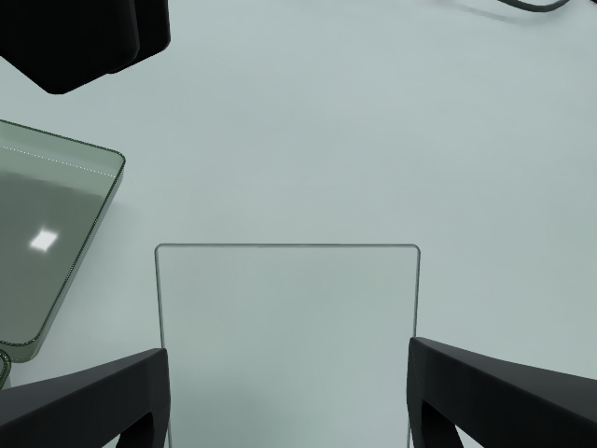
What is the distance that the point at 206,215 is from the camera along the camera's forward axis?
13.10 inches

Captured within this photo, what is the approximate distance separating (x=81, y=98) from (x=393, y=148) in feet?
0.640

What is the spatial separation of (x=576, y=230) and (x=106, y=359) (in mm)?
302

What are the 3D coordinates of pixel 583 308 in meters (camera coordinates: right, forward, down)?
(0.165, 0.362, 0.049)

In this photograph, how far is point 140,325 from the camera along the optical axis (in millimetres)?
282

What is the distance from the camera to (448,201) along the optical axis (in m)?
0.391

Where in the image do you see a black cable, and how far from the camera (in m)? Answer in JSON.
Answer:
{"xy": [518, 3], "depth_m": 0.556}

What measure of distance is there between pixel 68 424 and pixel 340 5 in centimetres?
48.2

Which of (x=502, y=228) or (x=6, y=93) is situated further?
(x=502, y=228)

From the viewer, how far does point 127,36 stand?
3.39 inches

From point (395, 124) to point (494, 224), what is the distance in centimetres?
9.6

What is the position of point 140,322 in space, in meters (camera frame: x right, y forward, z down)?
(-0.072, 0.283, 0.045)

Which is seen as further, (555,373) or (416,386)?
(416,386)

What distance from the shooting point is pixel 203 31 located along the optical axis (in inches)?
17.21

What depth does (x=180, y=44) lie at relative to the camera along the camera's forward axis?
42.1 cm

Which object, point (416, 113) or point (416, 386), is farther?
point (416, 113)

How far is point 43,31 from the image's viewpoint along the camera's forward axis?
0.085m

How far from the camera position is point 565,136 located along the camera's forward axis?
0.473 meters
